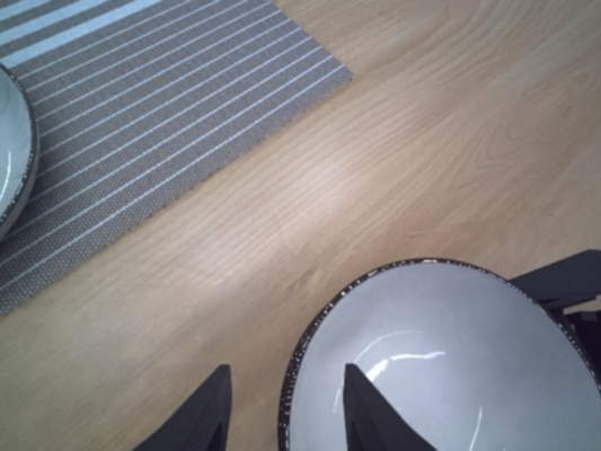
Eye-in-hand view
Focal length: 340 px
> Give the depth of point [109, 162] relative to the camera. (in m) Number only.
0.224
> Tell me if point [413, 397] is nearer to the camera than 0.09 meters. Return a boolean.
False
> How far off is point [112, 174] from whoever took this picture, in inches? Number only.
8.7
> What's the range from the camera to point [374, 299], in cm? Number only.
15.4
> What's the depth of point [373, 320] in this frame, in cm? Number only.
16.3
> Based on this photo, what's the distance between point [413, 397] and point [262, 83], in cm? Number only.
22.9
